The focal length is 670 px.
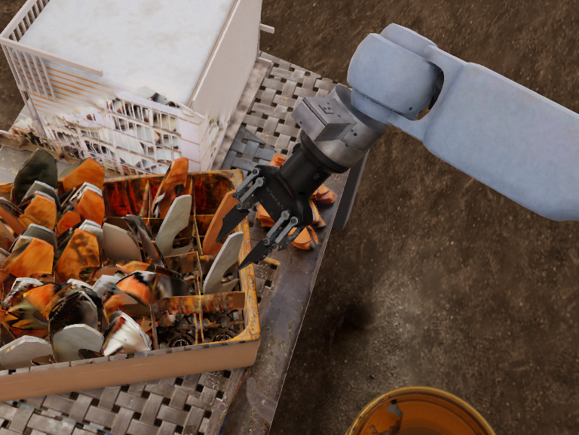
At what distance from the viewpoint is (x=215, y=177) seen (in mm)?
1071

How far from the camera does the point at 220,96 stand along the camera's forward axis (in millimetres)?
1099

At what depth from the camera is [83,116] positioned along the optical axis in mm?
1072

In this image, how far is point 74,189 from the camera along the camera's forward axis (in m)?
0.957

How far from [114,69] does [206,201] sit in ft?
0.868

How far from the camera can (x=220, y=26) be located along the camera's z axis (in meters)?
1.040

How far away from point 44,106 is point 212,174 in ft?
0.965

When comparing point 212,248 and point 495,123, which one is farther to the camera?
point 212,248

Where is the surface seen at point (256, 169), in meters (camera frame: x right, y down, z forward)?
(-0.039, -0.056, 0.791)

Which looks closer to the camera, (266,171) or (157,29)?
(266,171)

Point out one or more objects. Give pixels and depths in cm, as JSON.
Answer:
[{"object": "white slatted basket", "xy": [209, 143], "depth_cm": 113.0}]

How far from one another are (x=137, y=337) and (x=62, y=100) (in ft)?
1.357

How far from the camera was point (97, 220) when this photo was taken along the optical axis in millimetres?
995

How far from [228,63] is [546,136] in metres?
0.602

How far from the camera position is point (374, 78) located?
0.678 meters

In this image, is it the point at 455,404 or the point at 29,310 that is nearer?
the point at 29,310

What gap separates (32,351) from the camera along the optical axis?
875 millimetres

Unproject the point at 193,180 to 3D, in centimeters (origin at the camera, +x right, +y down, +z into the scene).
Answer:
(-15.3, -5.9, 107.2)
